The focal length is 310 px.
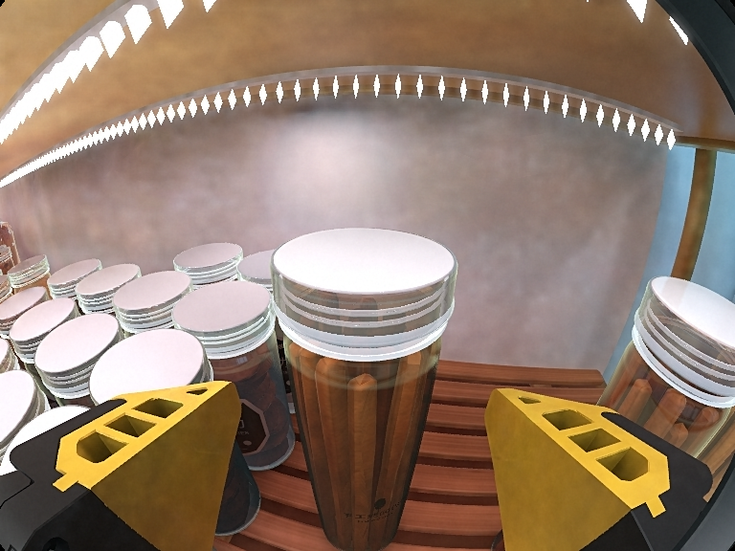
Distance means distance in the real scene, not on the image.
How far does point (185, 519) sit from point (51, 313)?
0.706ft

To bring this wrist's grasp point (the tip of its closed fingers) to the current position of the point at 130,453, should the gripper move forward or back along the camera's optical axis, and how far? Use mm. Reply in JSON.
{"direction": "back", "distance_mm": 49}

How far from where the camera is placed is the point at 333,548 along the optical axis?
0.156 metres

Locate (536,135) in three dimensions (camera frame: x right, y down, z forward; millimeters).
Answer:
(170, -141, 262)

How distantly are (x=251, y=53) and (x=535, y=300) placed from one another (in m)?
0.362

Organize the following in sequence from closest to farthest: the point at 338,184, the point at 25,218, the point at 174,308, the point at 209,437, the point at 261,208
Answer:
1. the point at 209,437
2. the point at 174,308
3. the point at 338,184
4. the point at 261,208
5. the point at 25,218

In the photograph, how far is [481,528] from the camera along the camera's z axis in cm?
16.5

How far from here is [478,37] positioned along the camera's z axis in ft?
0.376

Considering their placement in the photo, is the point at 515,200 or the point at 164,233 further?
the point at 164,233

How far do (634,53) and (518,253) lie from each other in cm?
25.4

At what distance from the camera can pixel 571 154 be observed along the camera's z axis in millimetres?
260

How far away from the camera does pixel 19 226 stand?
0.551 meters

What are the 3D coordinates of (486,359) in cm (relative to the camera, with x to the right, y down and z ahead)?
(15.3, 10.8, 37.5)

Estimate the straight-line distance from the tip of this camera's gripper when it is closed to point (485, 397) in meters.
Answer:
0.257

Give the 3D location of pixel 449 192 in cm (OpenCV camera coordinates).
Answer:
(8.4, -8.5, 30.6)

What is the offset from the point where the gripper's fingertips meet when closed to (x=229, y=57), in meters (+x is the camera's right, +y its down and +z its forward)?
(-0.082, -0.171, 0.055)

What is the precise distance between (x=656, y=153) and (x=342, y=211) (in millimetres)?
377

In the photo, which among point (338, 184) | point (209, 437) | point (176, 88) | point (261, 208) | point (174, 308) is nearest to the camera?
point (209, 437)

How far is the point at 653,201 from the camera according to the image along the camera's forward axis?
0.818 ft

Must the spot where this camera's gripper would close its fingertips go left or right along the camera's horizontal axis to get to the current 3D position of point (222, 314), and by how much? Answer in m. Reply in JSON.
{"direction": "left", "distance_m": 0.082}

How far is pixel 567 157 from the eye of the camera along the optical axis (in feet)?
0.859

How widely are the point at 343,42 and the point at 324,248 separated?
12.6 cm

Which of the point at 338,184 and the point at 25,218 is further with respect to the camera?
the point at 25,218

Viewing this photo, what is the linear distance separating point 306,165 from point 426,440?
0.302m

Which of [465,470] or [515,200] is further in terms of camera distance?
[515,200]

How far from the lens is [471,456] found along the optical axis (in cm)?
23.1

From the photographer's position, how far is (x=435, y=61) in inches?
6.59
